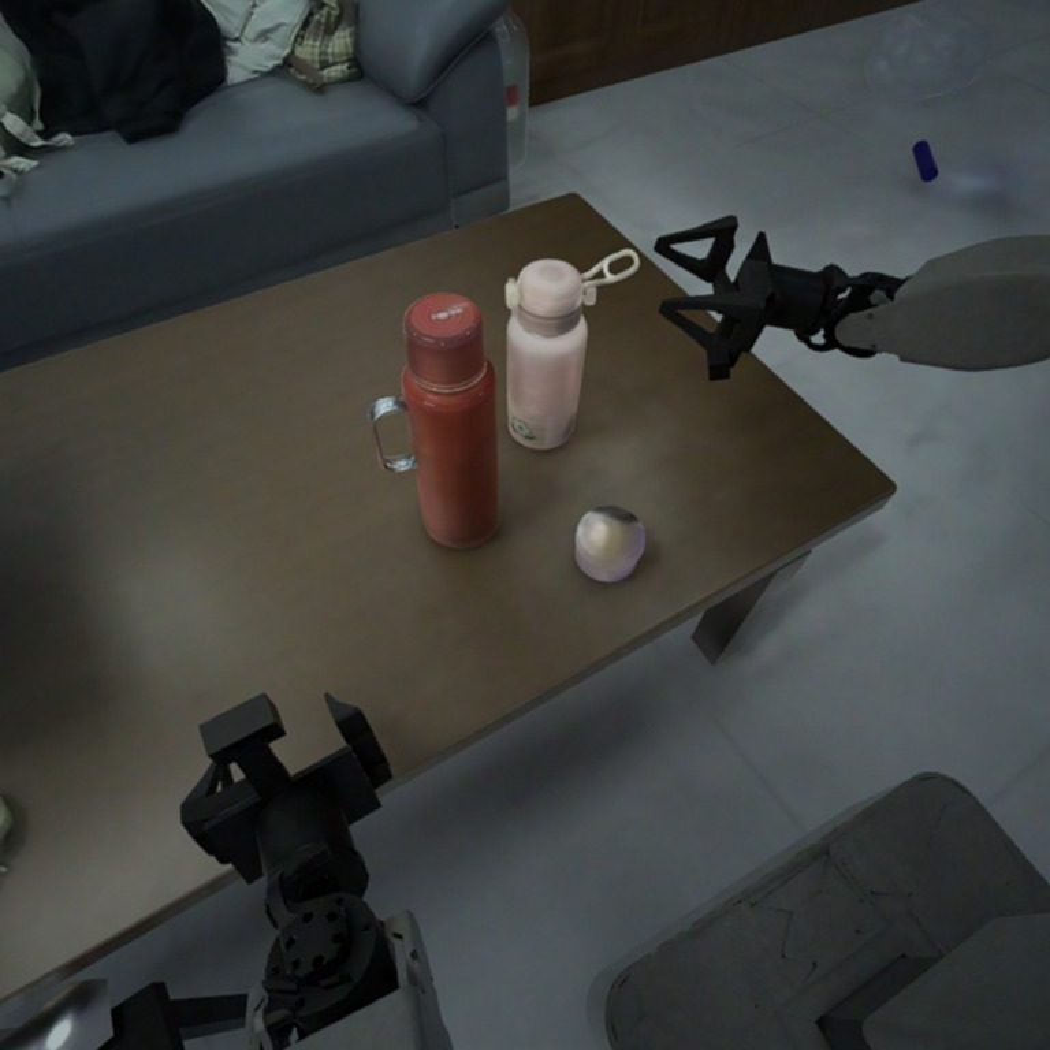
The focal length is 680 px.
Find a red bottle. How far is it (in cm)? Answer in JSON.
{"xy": [465, 464], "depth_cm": 60.4}
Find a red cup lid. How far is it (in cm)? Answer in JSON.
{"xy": [449, 356], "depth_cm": 50.8}
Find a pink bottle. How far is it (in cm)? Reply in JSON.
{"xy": [553, 397], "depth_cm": 71.9}
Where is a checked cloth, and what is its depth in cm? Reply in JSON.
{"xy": [326, 40], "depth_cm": 137.9}
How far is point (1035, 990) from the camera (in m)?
0.42
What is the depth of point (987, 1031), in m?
0.41
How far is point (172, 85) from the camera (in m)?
1.25
